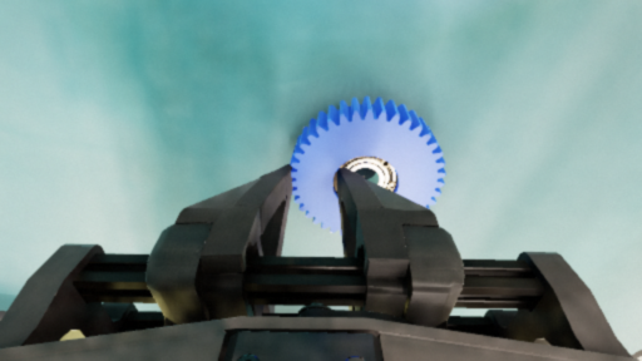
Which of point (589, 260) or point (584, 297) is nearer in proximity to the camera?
point (584, 297)

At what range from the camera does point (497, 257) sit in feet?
0.766

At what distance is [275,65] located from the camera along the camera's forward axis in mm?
159

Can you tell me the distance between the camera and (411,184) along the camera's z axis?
157 millimetres

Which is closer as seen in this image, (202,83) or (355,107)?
(355,107)

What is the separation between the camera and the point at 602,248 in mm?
223

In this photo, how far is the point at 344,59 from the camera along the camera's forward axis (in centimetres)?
15.5

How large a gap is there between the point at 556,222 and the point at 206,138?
0.249 m

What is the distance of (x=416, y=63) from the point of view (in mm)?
154

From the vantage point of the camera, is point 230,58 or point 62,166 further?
point 62,166

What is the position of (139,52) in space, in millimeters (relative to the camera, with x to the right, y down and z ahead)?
(-97, -69, 158)

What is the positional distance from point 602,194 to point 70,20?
332 mm

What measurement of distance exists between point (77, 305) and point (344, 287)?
75 millimetres

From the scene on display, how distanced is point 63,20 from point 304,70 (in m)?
0.126

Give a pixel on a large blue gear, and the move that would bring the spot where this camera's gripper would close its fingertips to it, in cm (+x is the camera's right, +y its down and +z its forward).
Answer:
(395, 144), offset (4.0, -1.5, -1.9)

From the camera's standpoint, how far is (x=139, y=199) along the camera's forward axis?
0.217 meters

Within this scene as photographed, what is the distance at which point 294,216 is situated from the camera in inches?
8.62

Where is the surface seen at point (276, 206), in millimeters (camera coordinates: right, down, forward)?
(-19, 11, 123)
